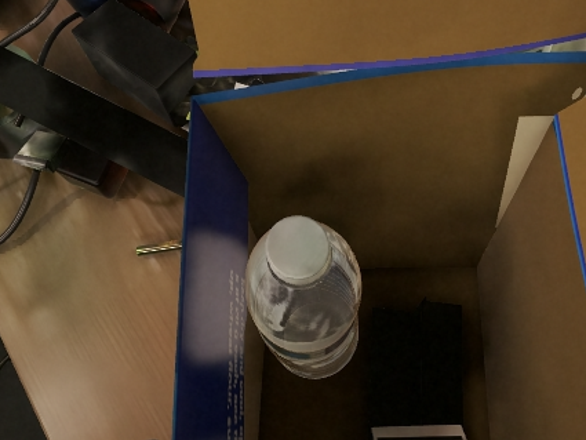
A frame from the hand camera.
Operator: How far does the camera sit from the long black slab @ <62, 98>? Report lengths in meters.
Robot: Maybe 0.459 meters.
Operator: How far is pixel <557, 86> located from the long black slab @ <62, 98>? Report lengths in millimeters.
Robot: I get 346 millimeters.
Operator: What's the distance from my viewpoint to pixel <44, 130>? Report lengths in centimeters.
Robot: 51.4 centimeters or so.
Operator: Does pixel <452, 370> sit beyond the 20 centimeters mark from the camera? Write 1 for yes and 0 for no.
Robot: 1
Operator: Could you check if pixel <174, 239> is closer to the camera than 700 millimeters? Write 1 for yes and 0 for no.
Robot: 1
